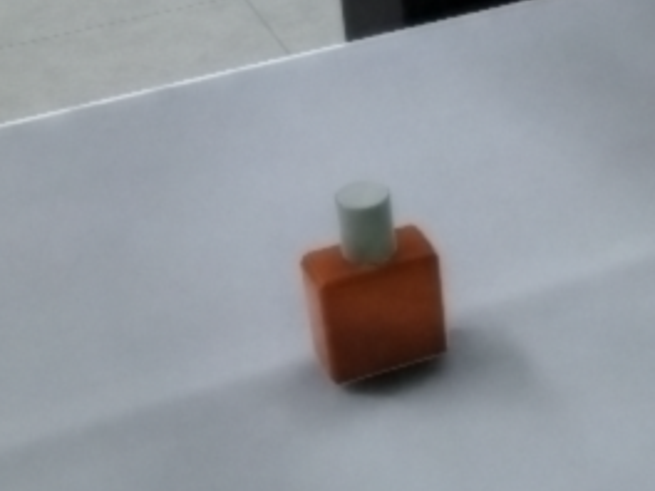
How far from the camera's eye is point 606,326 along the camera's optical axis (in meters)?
0.276

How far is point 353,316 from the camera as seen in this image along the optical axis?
0.261 m

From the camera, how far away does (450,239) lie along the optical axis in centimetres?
31.0

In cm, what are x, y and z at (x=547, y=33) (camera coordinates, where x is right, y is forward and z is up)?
(6.0, 39.3, 5.8)

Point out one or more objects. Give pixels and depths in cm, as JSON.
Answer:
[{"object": "bottle", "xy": [400, 276], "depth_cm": 26.0}]

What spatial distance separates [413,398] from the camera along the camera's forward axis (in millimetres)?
264

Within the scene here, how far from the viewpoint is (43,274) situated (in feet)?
1.041

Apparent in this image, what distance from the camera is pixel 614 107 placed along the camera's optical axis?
1.155 ft

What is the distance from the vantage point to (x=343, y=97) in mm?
373

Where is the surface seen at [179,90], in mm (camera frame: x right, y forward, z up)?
(-39, 388, 41)

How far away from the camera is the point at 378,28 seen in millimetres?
880

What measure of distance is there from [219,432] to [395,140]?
113mm
